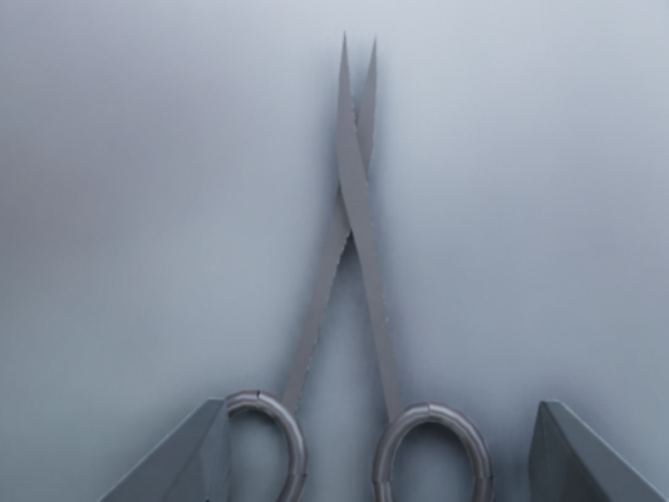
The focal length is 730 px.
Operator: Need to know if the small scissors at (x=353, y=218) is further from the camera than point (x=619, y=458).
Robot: Yes
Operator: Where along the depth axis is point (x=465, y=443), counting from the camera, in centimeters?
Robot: 11.3 cm
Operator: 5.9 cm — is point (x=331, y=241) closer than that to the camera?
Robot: No
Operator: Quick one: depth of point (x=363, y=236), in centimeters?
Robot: 11.6 cm
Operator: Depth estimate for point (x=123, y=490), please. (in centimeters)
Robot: 8.3 cm
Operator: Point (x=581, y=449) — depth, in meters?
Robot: 0.090 m
